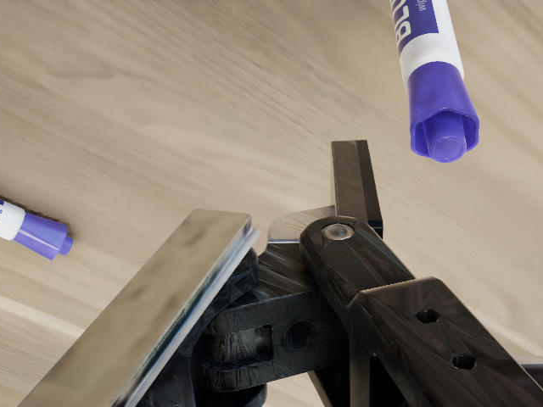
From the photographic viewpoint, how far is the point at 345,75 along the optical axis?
0.339 meters

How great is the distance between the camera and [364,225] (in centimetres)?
12.1

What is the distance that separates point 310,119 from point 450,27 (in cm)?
12.9

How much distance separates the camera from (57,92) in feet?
1.143

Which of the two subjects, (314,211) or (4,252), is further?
(4,252)

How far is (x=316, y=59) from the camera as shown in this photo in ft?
1.093

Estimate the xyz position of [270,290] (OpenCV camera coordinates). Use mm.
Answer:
(0, 13, 116)

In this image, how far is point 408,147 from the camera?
1.211 ft

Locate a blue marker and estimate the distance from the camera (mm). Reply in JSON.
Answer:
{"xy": [419, 25], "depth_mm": 231}

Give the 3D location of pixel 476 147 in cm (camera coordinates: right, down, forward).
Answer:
(9.6, -2.6, 36.9)

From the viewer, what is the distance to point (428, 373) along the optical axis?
0.271 feet

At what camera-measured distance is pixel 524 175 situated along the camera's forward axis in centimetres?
38.2

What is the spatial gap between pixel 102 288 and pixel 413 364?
0.388 m

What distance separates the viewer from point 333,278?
0.354ft

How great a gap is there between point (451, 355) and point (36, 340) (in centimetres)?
44.9

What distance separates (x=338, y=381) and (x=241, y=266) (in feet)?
0.086

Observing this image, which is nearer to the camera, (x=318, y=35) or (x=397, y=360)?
(x=397, y=360)

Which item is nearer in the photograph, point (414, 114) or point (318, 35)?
point (414, 114)
